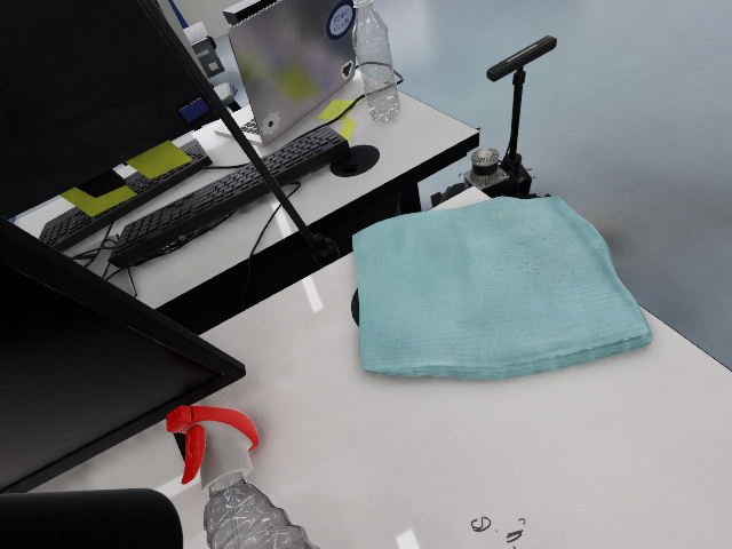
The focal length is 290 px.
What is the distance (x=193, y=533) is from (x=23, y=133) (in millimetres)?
476

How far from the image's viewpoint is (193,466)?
8.18 inches

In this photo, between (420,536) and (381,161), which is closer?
(420,536)

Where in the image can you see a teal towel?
(504, 254)

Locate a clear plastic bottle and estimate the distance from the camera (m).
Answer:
[374,41], 0.461 m

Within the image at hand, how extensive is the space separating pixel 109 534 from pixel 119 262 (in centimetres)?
47.6

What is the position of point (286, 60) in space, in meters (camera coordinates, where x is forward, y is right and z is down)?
(0.540, -0.146, -0.395)

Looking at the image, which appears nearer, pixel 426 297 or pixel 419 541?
pixel 419 541

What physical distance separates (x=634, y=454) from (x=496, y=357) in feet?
0.34

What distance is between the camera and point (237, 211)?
520 millimetres

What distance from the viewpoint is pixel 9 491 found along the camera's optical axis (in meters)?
0.26

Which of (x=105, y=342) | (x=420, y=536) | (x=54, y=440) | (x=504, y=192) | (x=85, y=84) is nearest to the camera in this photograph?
(x=105, y=342)

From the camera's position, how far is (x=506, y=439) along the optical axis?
23.1 centimetres

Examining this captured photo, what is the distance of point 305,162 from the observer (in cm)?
49.8

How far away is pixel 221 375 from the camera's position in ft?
0.86

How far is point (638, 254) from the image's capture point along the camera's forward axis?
1092 mm

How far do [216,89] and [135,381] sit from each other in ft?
5.16

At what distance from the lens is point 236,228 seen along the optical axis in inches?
19.27

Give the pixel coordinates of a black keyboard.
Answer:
(200, 214)

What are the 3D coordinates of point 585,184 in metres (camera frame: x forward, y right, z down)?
(1.349, 1.007, -0.413)
